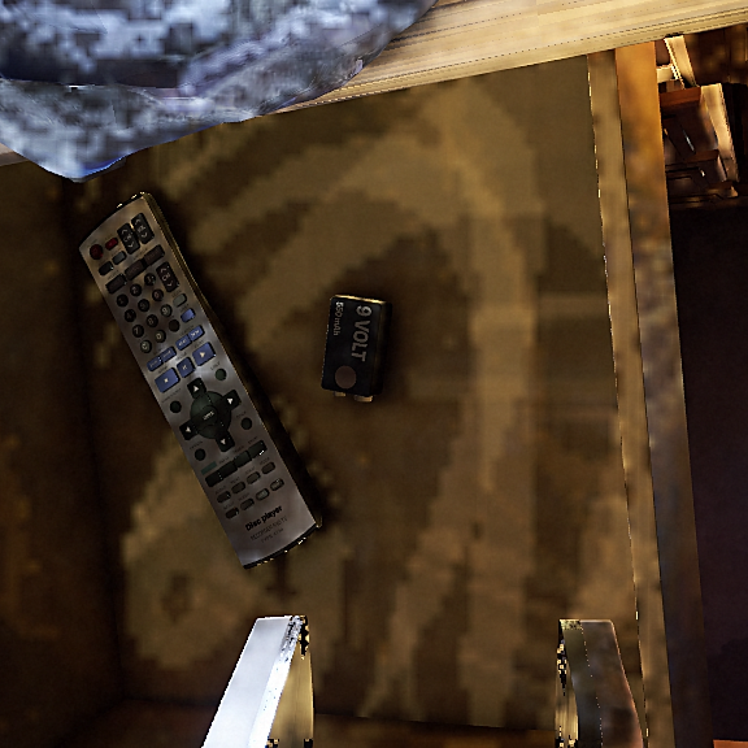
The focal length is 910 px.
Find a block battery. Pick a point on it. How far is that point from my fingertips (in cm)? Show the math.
Where the fingertips would meet: at (433, 684), depth ≈ 12.1 cm
Block battery: at (352, 361), depth ≈ 42.6 cm
Forward = object depth - fingertip depth = 42.6 - 12.1 = 30.5 cm
Right of the fingertips ≈ -4.8 cm
Down from the fingertips ≈ -4.7 cm
Total distance = √(forward² + right² + down²) = √(30.5² + (-4.8)² + (-4.7)²) = 31.2 cm
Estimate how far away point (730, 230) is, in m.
0.959
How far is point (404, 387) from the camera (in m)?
0.438
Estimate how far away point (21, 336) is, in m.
0.458
